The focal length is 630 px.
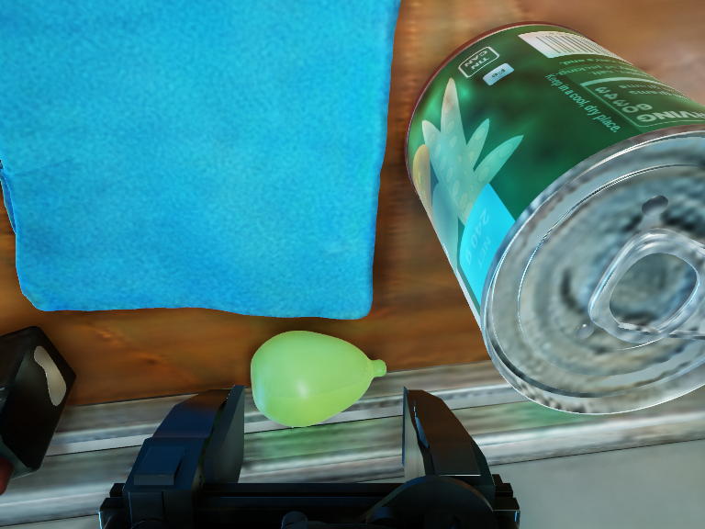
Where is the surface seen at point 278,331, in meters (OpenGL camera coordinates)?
(-0.026, -0.023, -0.218)

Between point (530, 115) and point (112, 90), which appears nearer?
point (530, 115)

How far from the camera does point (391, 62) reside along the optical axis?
16.6 centimetres

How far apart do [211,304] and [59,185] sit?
0.056m

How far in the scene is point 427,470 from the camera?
14.8 cm

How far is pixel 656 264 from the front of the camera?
4.92 inches

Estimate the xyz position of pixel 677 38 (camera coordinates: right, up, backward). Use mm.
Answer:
(92, 64, -178)

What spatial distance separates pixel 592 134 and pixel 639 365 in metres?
0.056

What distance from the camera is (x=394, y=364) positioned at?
23.3 centimetres

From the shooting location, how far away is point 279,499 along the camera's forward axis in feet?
0.497

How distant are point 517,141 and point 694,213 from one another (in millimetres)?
35

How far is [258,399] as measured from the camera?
198 mm

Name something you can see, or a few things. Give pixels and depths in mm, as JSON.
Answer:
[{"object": "lime-green toy", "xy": [300, 359], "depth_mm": 198}]

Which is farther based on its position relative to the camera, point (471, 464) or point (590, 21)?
point (590, 21)

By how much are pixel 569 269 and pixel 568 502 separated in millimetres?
104

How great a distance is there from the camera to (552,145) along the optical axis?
0.116 meters

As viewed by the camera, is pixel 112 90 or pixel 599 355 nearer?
pixel 599 355

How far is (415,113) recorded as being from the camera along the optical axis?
177 mm
